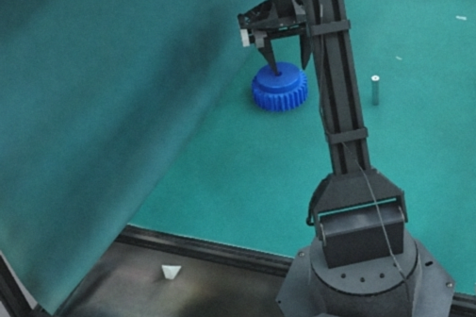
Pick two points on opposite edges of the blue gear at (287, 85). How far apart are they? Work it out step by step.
Physical span ≈ 9.5 cm
Endpoints: (252, 91), (307, 82)
Apparent span = √((307 − 252)² + (91 − 82)²) = 56 px
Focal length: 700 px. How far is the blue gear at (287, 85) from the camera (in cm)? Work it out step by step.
Distance from the camera = focal length × physical span / apparent span = 700 × 9.5 / 56 = 118.8 cm
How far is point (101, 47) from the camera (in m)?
0.93
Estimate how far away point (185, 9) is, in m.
1.13
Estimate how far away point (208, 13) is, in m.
1.21
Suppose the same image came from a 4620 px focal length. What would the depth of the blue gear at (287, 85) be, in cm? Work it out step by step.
Distance from the camera = focal length × physical span / apparent span = 4620 × 9.5 / 56 = 783.8 cm
